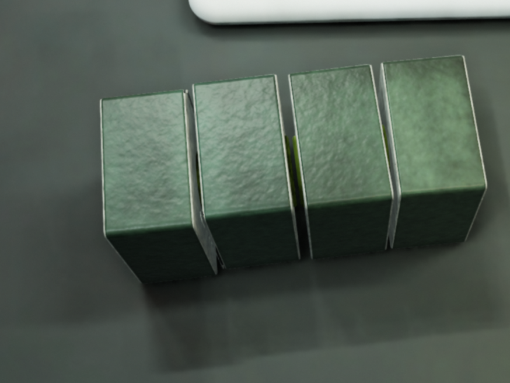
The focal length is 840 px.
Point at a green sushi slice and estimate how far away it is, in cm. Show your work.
Location: (239, 119)
Endpoints: (232, 78), (258, 265)
Size in pixels = √((258 - 232)² + (265 - 78)²) = 189 px
Physical size ≈ 4.9 cm
Depth = focal length × physical size / size in pixels = 840 × 4.9 / 189 = 21.8 cm
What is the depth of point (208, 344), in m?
0.22
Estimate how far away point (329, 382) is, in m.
0.21
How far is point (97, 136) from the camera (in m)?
0.24
